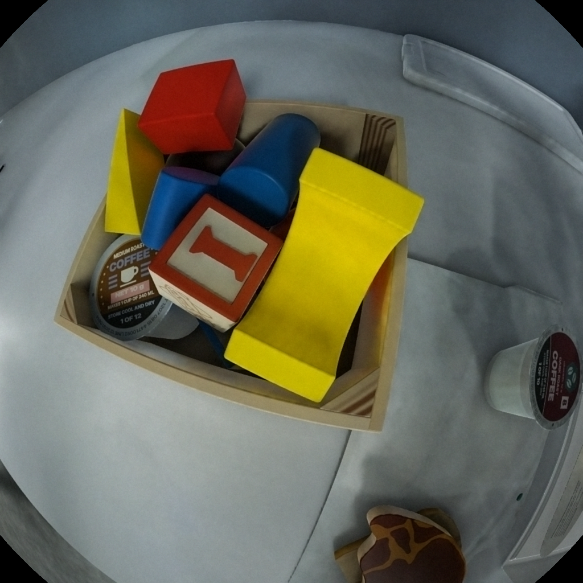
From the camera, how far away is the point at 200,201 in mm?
73

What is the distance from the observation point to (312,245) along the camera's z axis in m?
0.078

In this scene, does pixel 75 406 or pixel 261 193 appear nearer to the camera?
pixel 261 193

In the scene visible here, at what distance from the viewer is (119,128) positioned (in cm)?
8.5

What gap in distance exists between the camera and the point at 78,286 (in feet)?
0.292

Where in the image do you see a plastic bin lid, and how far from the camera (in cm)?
(477, 81), 19.7 cm

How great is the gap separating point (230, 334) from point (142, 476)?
0.115m

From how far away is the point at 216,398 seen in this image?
0.126m

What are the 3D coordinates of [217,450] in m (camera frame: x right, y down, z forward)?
(-0.039, 0.084, 0.117)

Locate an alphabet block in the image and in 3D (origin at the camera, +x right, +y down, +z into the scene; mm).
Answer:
[208,238], at (-24, -15, 72)

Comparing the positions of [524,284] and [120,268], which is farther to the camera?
[524,284]

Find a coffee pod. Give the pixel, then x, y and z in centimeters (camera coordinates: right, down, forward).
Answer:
(533, 388), at (10.1, 4.0, 7.1)

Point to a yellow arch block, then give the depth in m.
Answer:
(306, 321), 0.077 m

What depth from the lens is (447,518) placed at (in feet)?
0.281

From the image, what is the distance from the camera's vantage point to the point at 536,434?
0.320ft

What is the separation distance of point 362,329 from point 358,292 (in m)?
0.040

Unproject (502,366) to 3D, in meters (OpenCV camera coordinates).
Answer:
(0.108, 0.038, 0.100)

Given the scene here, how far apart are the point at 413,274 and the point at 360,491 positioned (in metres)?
0.121

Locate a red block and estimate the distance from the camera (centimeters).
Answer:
[213,118], 8.3 centimeters

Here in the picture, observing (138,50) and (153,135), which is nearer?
(153,135)

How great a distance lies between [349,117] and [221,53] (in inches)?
12.43

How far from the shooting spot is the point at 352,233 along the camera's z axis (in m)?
0.070
